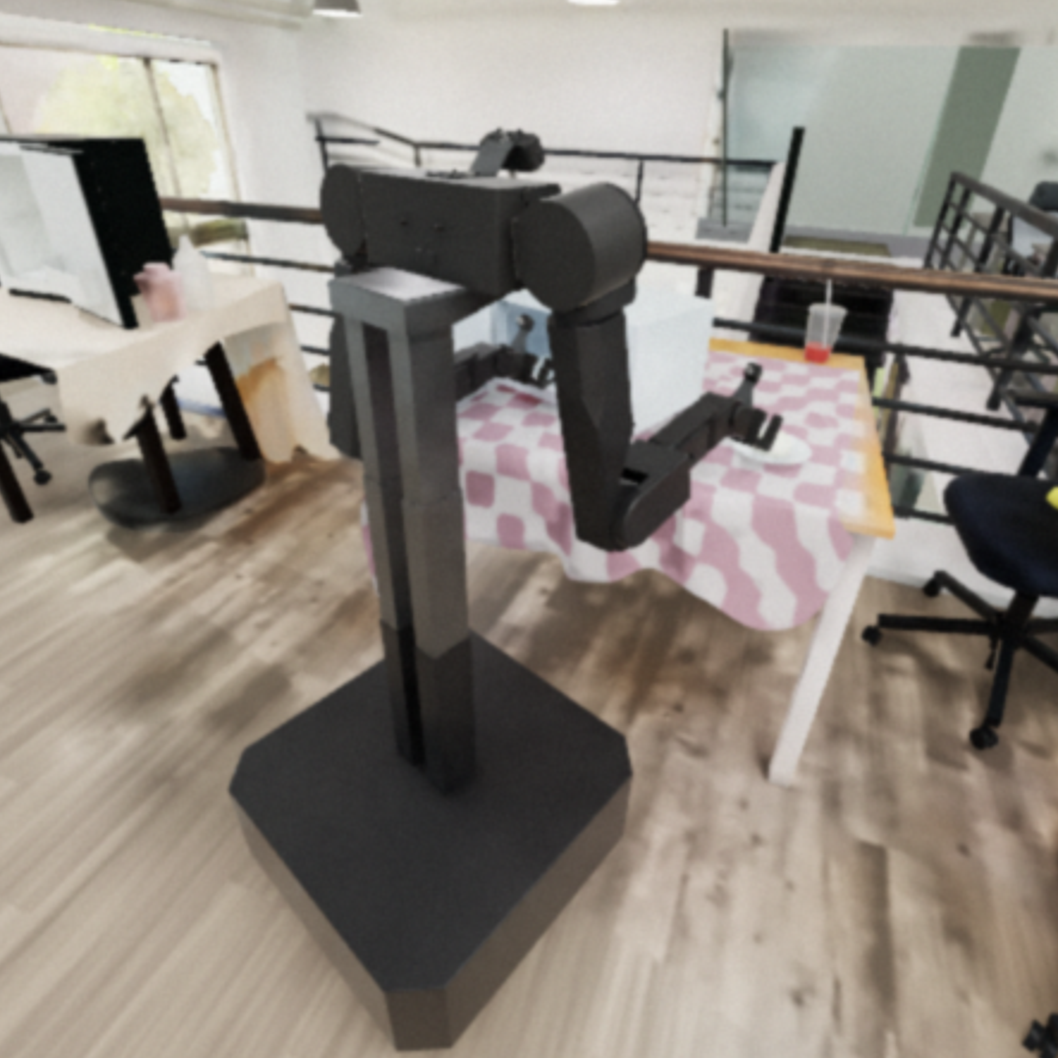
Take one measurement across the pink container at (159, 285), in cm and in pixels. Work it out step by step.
Physical span ≈ 16.8 cm
Edge pixels: (157, 263), (163, 321)
Span in pixels = √((163 − 157)² + (321 − 263)²) = 58 px
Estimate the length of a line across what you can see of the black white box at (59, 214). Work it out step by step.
Physical span ≈ 50.1 cm
Edge pixels: (59, 134), (59, 302)
Span in pixels = 302 − 134 = 168 px
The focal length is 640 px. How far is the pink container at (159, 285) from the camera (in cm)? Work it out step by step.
Distance from the camera = focal length × physical span / span in pixels = 640 × 16.8 / 58 = 185.4 cm
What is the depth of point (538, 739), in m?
1.32
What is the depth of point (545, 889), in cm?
111.6
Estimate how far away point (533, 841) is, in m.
1.13
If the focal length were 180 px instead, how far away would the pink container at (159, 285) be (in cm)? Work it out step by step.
Distance from the camera = focal length × physical span / span in pixels = 180 × 16.8 / 58 = 52.1 cm
